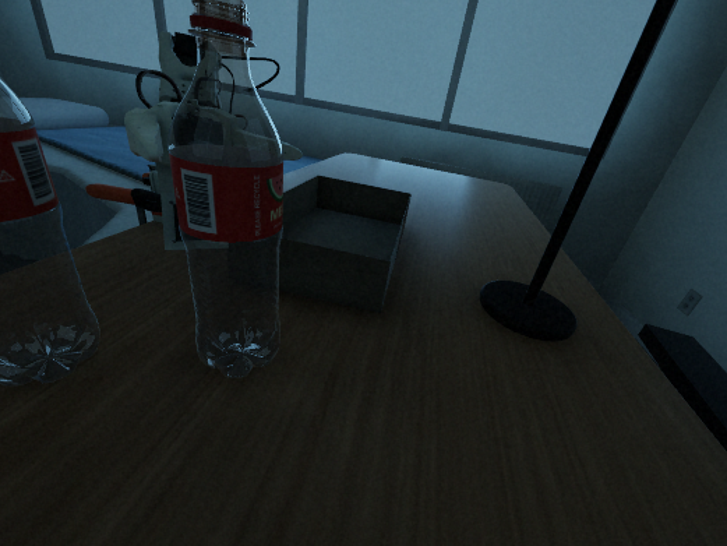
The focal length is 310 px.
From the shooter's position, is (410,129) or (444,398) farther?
(410,129)

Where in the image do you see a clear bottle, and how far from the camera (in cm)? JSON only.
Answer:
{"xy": [230, 193], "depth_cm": 18.0}

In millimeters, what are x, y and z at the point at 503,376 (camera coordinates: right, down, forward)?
(136, 99, 301)

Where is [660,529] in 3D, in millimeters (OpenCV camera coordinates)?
(193, 165, 198)

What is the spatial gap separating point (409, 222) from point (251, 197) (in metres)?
0.504

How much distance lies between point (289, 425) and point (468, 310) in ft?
0.833

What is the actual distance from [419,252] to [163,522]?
1.455 feet

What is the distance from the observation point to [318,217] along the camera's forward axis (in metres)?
0.605

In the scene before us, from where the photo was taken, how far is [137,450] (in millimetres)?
206

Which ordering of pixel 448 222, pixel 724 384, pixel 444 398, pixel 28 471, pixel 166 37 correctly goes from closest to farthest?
1. pixel 28 471
2. pixel 444 398
3. pixel 166 37
4. pixel 724 384
5. pixel 448 222

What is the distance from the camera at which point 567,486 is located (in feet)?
0.708

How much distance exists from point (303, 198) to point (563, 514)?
20.62 inches

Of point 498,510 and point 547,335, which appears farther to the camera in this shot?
point 547,335

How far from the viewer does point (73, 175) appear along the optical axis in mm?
1275

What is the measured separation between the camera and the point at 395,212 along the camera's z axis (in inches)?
24.45

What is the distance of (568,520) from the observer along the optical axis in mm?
198

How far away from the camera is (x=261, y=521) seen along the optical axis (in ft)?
0.593

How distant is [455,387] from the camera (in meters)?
0.281
